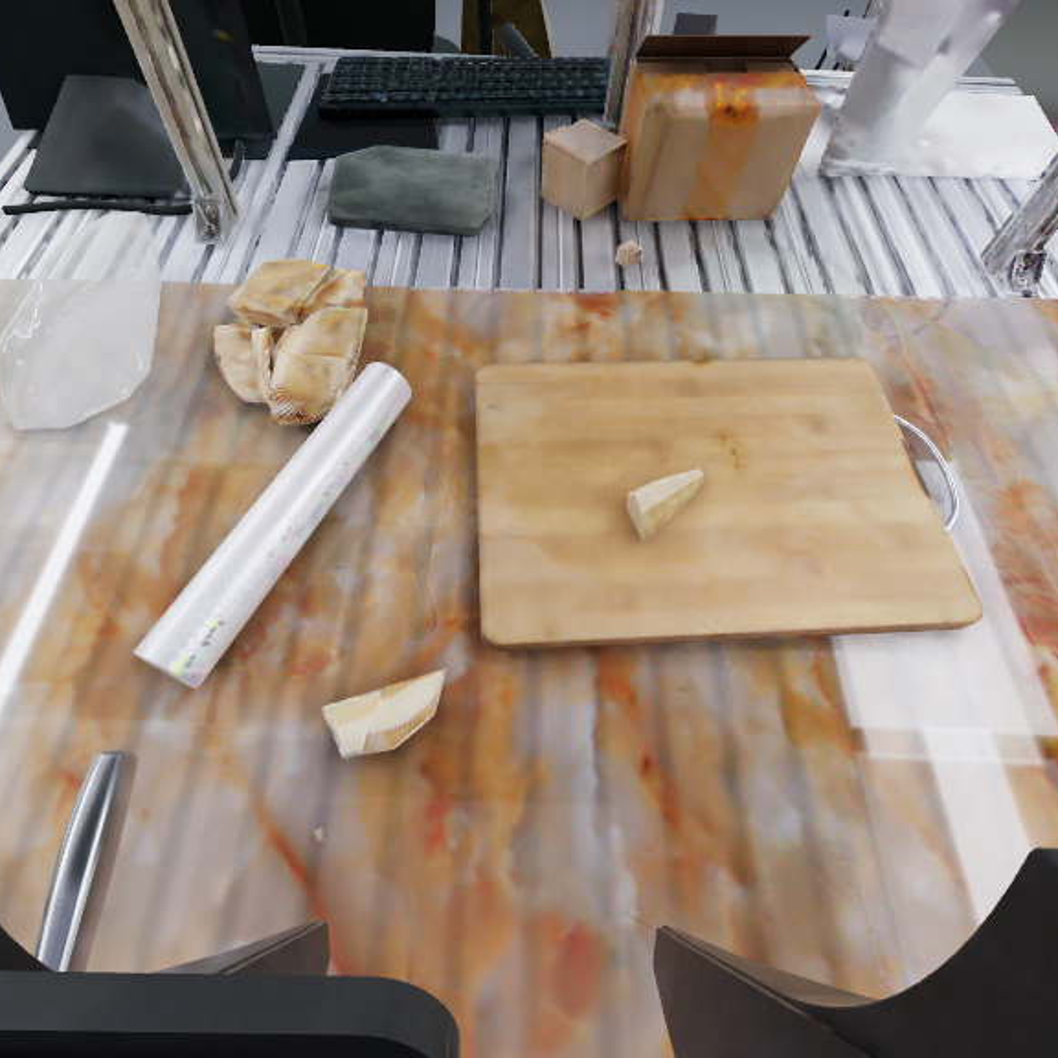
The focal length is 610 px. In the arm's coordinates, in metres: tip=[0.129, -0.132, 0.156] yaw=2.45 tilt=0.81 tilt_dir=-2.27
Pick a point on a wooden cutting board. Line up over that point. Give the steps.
Wooden cutting board: at (794, 562)
Where the gripper would land: (493, 904)
Error right in the image ≈ 0.200 m
Error up in the image ≈ 0.203 m
Image right, in the arm's axes = (cos(yaw), sin(yaw)) = (cos(2.45), sin(2.45)) = (-0.770, 0.638)
Image up, in the arm's axes = (-sin(yaw), cos(yaw)) = (-0.638, -0.770)
Move = error right * image right + error up * image up = 0.200 * (-0.770, 0.638) + 0.203 * (-0.638, -0.770) = (-0.284, -0.029) m
Target = tip + move = (0.129, -0.132) + (-0.284, -0.029) = (-0.155, -0.161) m
Distance to move = sqrt((-0.284)^2 + (-0.029)^2) = 0.285 m
Lined up before the move (within 0.02 m)? 0.285 >= 0.02, so no
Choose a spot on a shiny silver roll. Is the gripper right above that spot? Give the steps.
Shiny silver roll: at (221, 605)
Where the gripper would land: (493, 904)
Error right in the image ≈ -0.170 m
Error up in the image ≈ 0.153 m
Image right, in the arm's axes = (cos(yaw), sin(yaw)) = (cos(2.45), sin(2.45)) = (-0.770, 0.638)
Image up, in the arm's axes = (-sin(yaw), cos(yaw)) = (-0.638, -0.770)
Move = error right * image right + error up * image up = -0.170 * (-0.770, 0.638) + 0.153 * (-0.638, -0.770) = (0.033, -0.226) m
Target = tip + move = (0.129, -0.132) + (0.033, -0.226) = (0.162, -0.358) m
Distance to move = sqrt(0.033^2 + (-0.226)^2) = 0.228 m
Lined up (within 0.02 m)? 0.228 >= 0.02, so no
